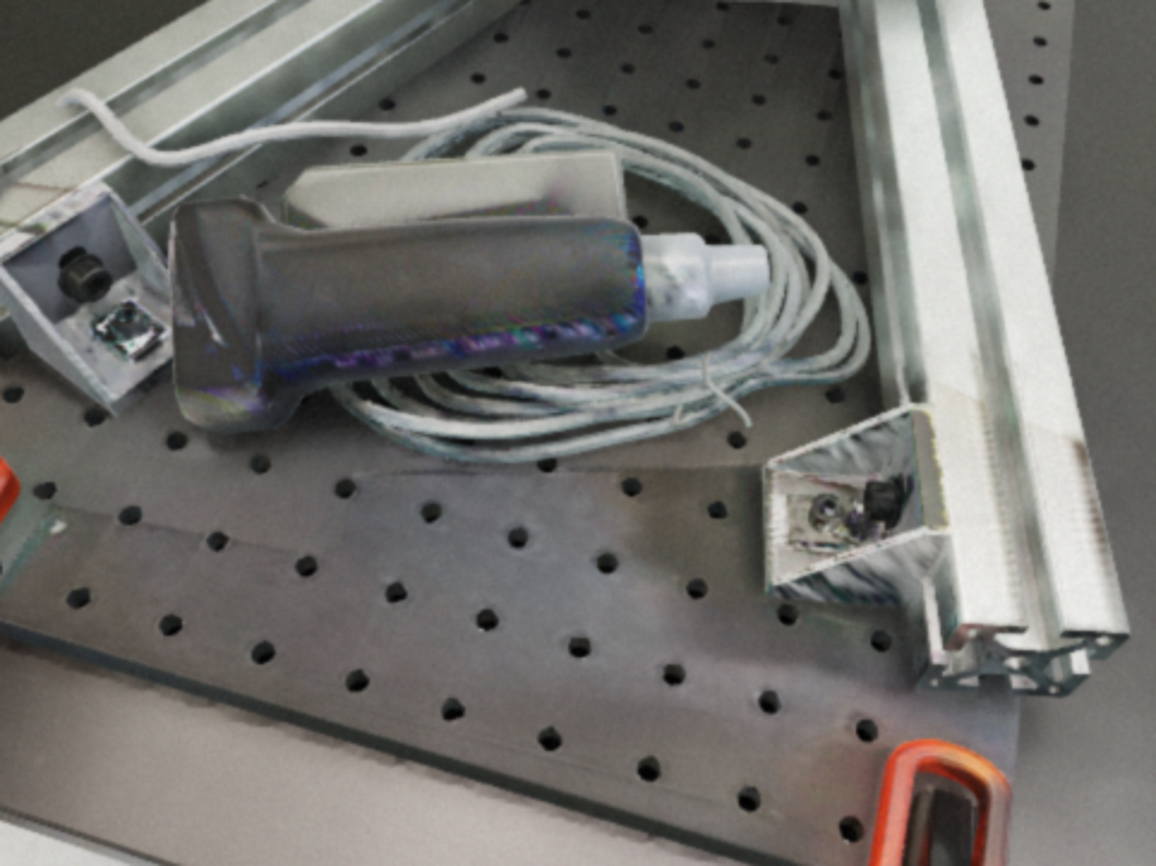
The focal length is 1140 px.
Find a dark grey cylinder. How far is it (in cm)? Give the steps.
Position in the image: (356, 245)
Endpoints: (433, 158), (481, 366)
Apparent size = √((481 - 433)² + (366 - 158)²) = 213 px
Actual size ≈ 5.9 cm
Distance from the camera = focal length · actual size / apparent size = 1140 · 5.9 / 213 = 31.6 cm
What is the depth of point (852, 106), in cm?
41.6
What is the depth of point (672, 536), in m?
0.31
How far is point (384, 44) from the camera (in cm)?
40.5
